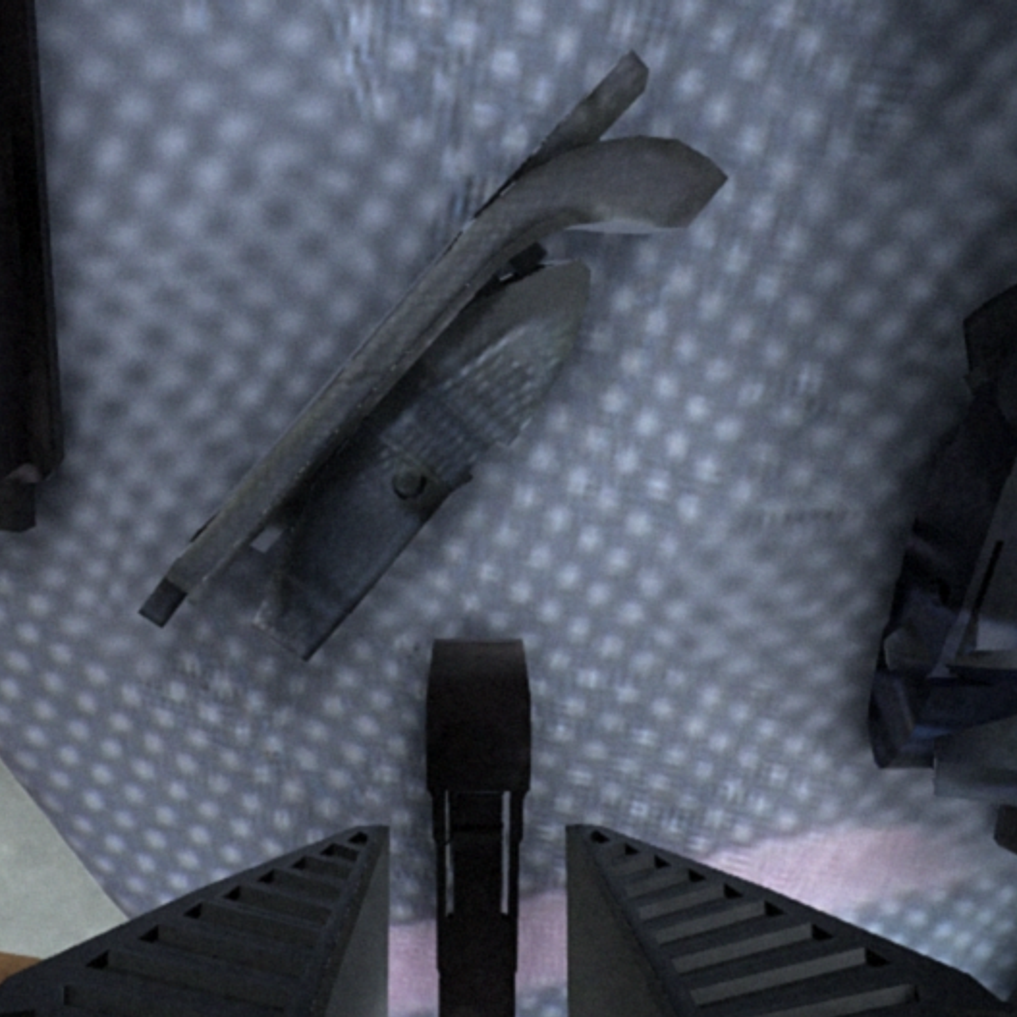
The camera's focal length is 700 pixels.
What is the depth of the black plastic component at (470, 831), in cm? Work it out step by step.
Physical size ≈ 1.2 cm
Endpoints: (432, 831), (522, 831)
Size in the image = 522 − 432 = 90 px
Distance = focal length × physical size / size in the image = 700 × 1.2 / 90 = 9.3 cm
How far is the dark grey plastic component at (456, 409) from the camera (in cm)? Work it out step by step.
Physical size ≈ 5.3 cm
Endpoints: (257, 630), (586, 265)
Size in the image = √((586 − 257)² + (630 − 265)²) = 491 px
Distance = focal length × physical size / size in the image = 700 × 5.3 / 491 = 7.6 cm
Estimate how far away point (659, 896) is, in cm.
6.9
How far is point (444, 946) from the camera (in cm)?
9.5
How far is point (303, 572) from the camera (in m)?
0.08
